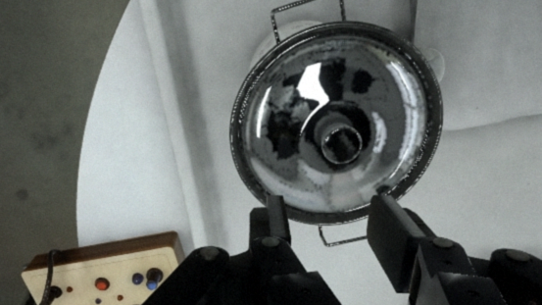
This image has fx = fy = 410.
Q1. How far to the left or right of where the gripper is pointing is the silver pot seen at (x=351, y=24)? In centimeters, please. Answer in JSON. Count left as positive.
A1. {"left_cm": -1.1}

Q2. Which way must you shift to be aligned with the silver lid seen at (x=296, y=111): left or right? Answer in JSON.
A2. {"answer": "left"}

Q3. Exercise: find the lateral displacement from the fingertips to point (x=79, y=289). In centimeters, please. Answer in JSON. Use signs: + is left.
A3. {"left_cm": 18.6}

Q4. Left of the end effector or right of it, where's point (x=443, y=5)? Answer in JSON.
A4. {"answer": "right"}

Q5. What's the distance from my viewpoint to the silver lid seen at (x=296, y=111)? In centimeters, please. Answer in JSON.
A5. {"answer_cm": 18.5}

